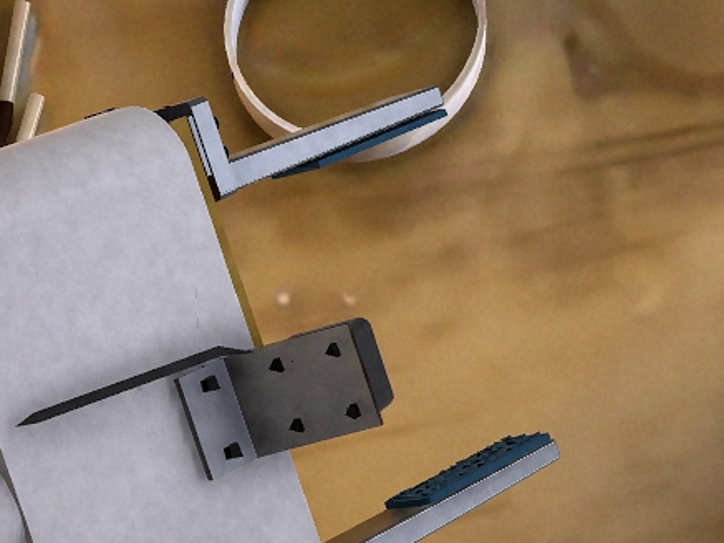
1. Could you estimate how far the spot at pixel (579, 237) is from the camera (cm)? Number only.
117.0
2. Quick one: depth of the spot at pixel (83, 240) (cm)? Number only.
77.8
3. Work out how far the spot at pixel (305, 184) is from the camera's viewpoint. Measure in cm. Number only.
117.7
